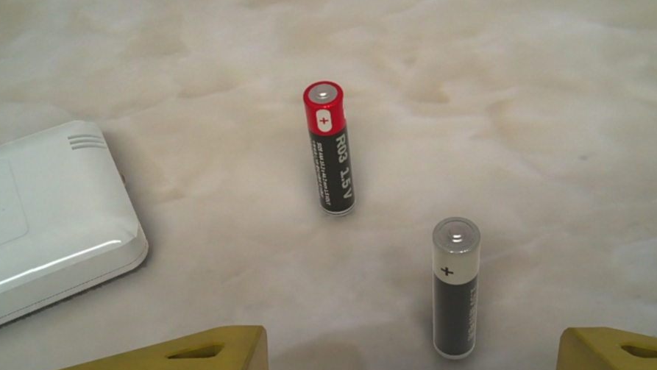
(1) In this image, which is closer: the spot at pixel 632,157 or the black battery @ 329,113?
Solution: The black battery @ 329,113
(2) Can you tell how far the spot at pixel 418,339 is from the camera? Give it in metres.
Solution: Roughly 0.212 m
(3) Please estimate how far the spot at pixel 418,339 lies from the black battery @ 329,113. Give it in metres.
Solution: Roughly 0.060 m
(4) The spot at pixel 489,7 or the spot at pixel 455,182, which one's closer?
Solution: The spot at pixel 455,182
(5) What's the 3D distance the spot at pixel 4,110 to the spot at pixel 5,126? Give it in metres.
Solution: Roughly 0.008 m
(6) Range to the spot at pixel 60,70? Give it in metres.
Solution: Roughly 0.297 m
